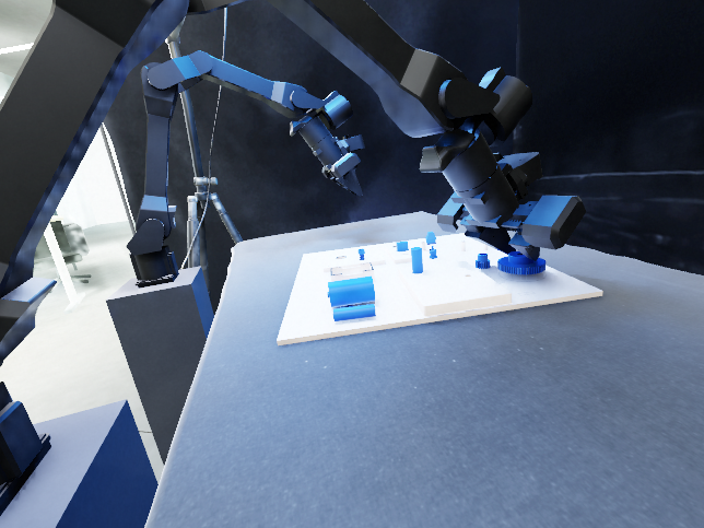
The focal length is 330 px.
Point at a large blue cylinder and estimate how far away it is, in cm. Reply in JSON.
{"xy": [352, 286], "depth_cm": 42.0}
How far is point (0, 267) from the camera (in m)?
0.192
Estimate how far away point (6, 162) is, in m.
0.187
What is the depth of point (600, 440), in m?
0.207
